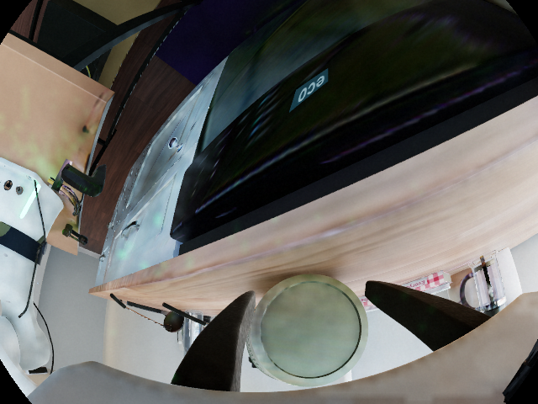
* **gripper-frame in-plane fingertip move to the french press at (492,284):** Right 15 inches / down 3 inches
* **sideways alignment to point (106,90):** Left 8 inches
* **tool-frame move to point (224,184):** Left 3 inches / up 3 inches / forward 2 inches
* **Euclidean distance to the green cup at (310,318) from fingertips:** 1 inch
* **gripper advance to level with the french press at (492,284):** 3 inches
